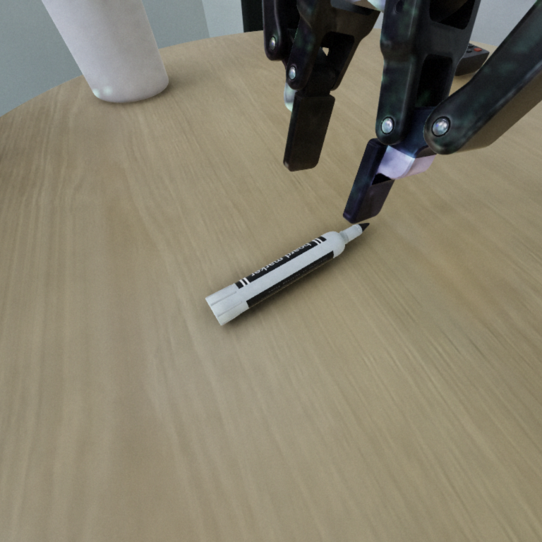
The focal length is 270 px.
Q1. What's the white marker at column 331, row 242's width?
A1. 0.7 inches

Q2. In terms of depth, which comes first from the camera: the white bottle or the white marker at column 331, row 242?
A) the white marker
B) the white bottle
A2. A

